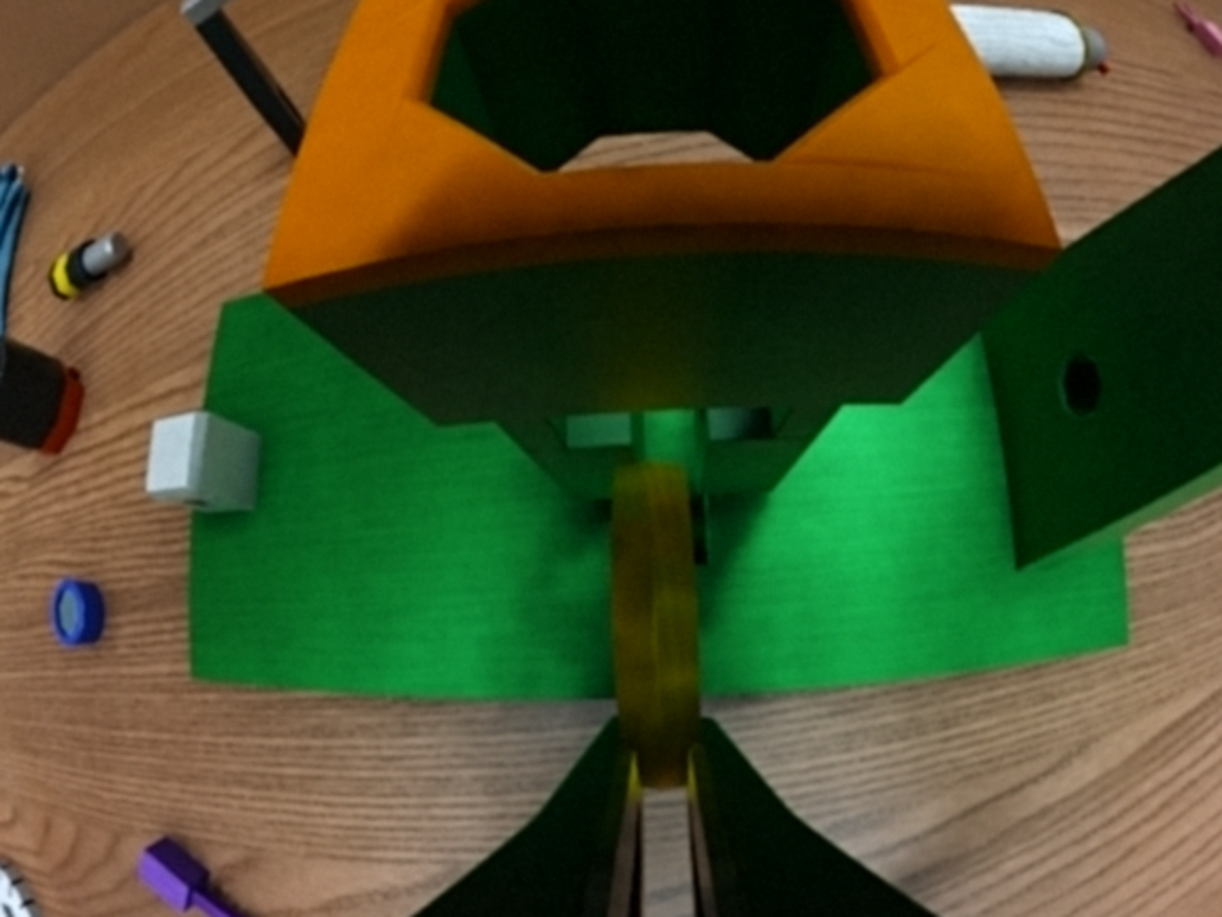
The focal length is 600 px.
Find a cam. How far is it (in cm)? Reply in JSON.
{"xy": [655, 617], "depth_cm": 6.9}
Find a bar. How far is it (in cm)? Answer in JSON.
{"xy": [246, 65], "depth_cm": 12.2}
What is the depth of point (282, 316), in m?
0.140
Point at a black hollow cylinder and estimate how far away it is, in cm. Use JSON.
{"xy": [50, 399], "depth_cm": 14.6}
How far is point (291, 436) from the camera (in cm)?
13.5
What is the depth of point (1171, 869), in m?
0.125
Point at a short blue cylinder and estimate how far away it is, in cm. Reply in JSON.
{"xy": [77, 606], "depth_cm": 14.0}
